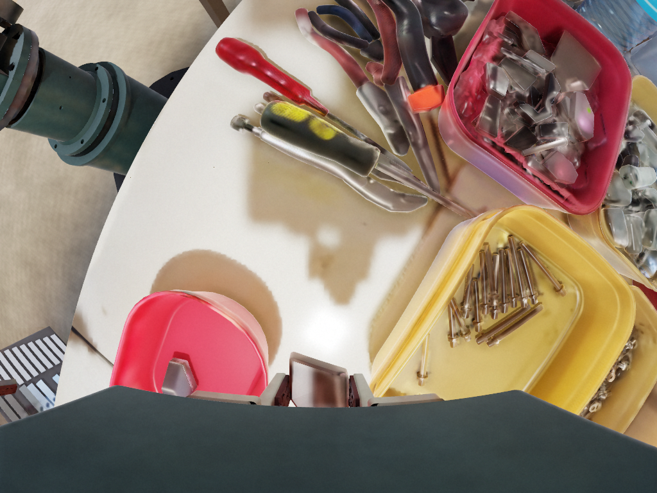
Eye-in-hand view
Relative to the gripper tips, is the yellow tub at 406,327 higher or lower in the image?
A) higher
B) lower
A)
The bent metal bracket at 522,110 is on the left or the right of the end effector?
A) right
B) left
A)
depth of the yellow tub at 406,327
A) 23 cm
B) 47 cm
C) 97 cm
A)
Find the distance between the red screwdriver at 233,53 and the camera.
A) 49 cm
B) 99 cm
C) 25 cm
C)
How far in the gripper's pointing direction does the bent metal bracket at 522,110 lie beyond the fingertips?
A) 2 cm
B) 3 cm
A)
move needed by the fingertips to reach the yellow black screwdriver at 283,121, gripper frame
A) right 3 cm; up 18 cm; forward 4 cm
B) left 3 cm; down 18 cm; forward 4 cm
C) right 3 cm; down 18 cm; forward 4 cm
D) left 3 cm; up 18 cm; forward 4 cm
D)
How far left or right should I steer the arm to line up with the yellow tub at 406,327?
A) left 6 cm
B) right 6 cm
B)
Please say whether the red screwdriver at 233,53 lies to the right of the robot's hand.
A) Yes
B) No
B)
